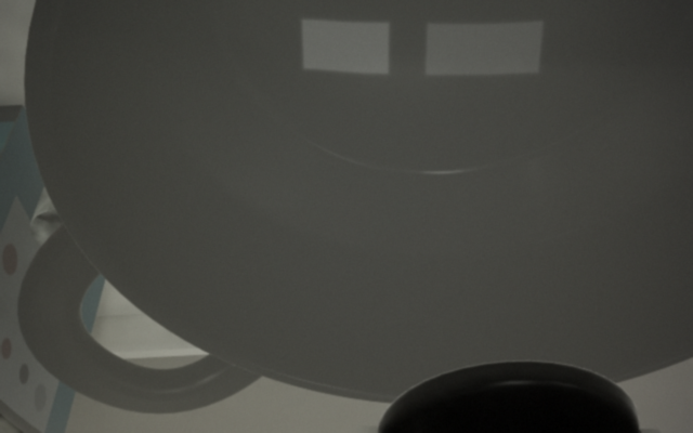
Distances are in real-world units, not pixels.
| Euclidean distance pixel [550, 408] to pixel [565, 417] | 0.4 centimetres |
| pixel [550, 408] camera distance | 14.5 centimetres |
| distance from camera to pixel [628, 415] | 15.1 centimetres |
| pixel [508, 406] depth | 14.5 centimetres |
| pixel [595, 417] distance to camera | 14.8 centimetres |
